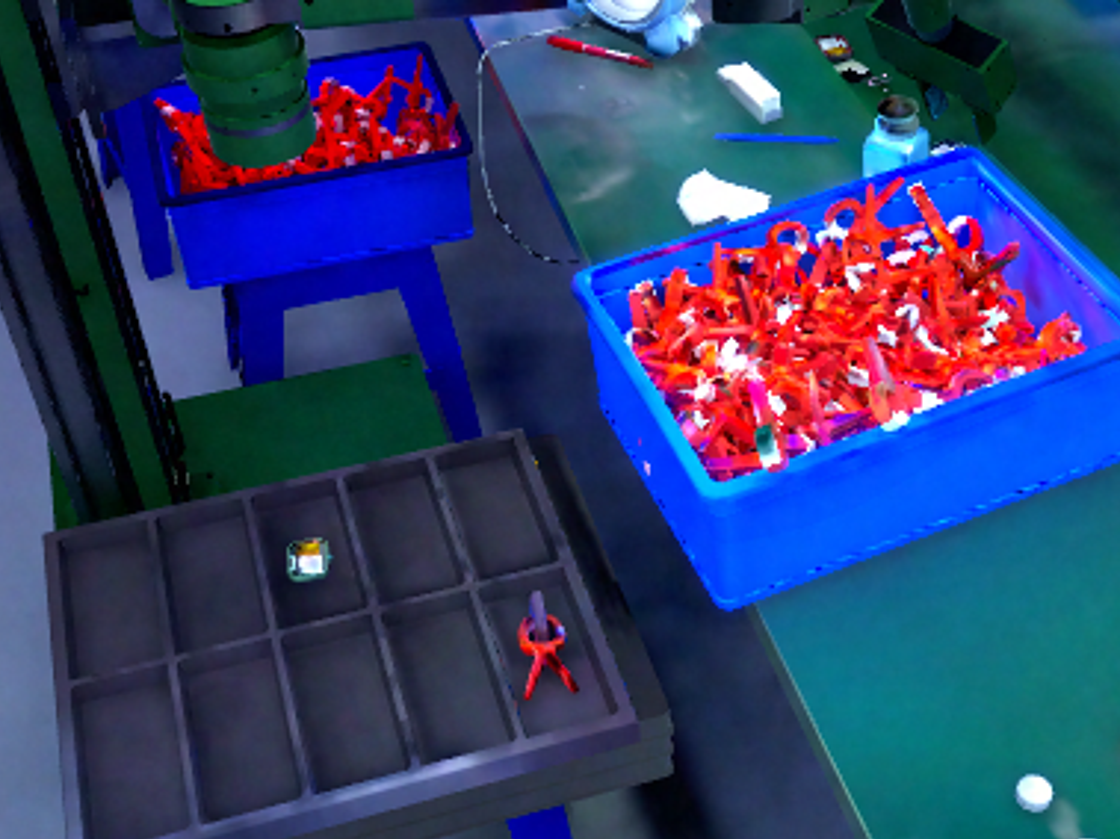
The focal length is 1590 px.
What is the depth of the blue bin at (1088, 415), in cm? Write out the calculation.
Real size ≈ 44.3 cm
Edges: (626, 451), (1107, 268)
Size in the image = sqrt((1107 - 626)^2 + (451 - 268)^2) = 515 px
Depth = focal length * real size / size in the image = 1590 * 44.3 / 515 = 136.8 cm
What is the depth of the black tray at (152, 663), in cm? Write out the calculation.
Real size ≈ 49.3 cm
Edges: (56, 715), (578, 573)
Size in the image = sqrt((578 - 56)^2 + (715 - 573)^2) = 541 px
Depth = focal length * real size / size in the image = 1590 * 49.3 / 541 = 144.9 cm
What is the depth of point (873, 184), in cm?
145.6
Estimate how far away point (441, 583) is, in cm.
155.8
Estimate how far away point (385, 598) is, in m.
1.544
